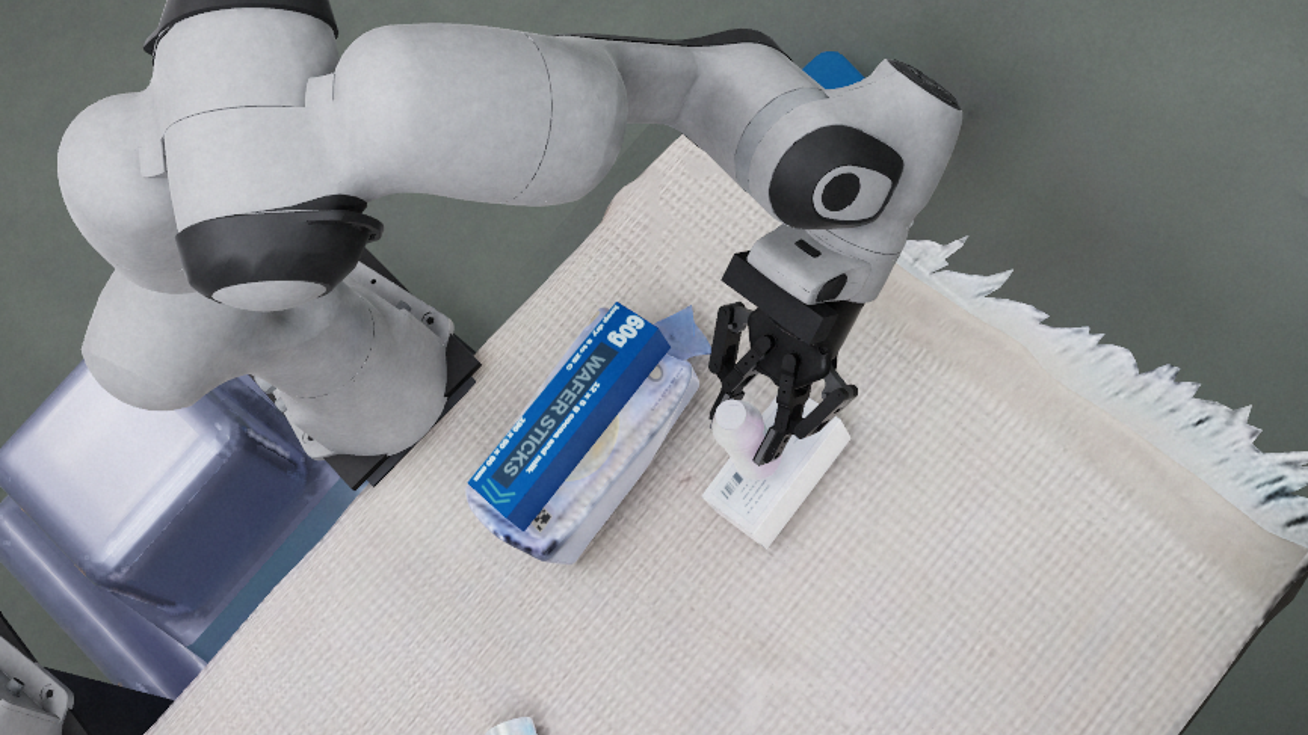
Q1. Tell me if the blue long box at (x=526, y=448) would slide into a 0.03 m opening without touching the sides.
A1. Nope

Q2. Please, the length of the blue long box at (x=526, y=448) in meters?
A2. Approximately 0.21 m

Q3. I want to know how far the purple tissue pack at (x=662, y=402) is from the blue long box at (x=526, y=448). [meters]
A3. Approximately 0.13 m

